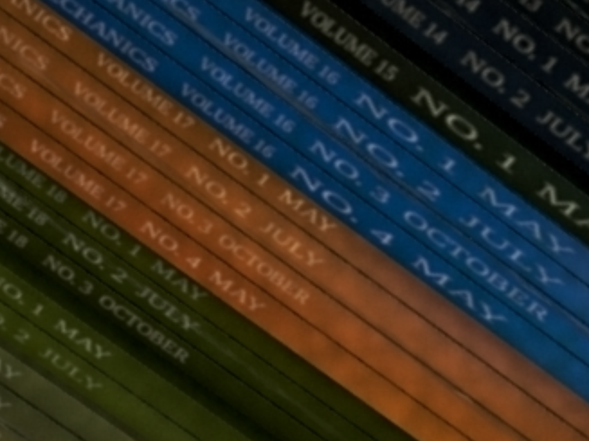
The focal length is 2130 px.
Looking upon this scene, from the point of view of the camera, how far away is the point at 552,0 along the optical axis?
1.182 ft

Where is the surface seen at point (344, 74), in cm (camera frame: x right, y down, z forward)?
(0.9, -2.5, 36.9)

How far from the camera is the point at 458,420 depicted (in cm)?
40.1

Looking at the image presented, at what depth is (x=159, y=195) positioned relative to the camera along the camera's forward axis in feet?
1.26

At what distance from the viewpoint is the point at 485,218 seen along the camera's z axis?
1.246 ft

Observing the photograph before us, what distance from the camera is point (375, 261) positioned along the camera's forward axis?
15.22 inches

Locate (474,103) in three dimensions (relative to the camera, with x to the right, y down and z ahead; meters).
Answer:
(0.032, -0.021, 0.373)

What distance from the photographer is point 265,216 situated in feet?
1.26

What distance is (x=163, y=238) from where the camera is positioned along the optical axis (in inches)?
15.34

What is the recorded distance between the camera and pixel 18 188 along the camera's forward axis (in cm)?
39.2

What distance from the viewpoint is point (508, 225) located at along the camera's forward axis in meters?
0.38

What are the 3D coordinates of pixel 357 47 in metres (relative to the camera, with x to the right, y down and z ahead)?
(0.011, -0.030, 0.367)
